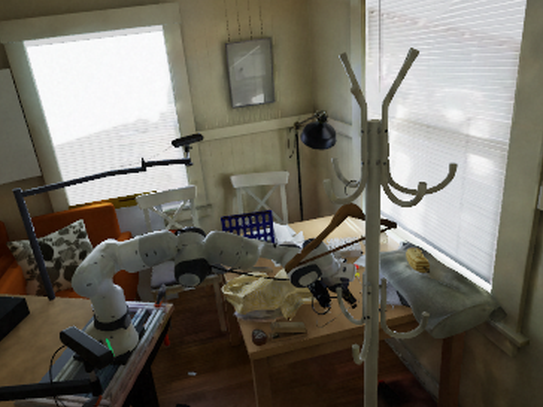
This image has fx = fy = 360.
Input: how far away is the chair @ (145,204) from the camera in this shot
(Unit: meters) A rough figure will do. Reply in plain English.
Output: The camera sees the chair @ (145,204) at a depth of 2.4 meters.
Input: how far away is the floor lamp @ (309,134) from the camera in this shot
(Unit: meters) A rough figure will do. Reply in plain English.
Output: The camera sees the floor lamp @ (309,134) at a depth of 2.1 meters.
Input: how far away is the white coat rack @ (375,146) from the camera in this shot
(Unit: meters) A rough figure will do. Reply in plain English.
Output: The camera sees the white coat rack @ (375,146) at a depth of 0.9 meters.
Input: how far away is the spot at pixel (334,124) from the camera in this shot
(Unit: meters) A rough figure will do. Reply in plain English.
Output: The camera sees the spot at pixel (334,124) at a depth of 2.4 meters.
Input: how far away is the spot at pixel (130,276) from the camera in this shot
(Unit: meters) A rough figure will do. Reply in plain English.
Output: The camera sees the spot at pixel (130,276) at a depth of 2.4 meters.
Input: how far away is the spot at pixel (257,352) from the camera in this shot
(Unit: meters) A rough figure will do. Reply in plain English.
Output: The camera sees the spot at pixel (257,352) at a depth of 1.4 meters.
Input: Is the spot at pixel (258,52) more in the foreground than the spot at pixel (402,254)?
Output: No.
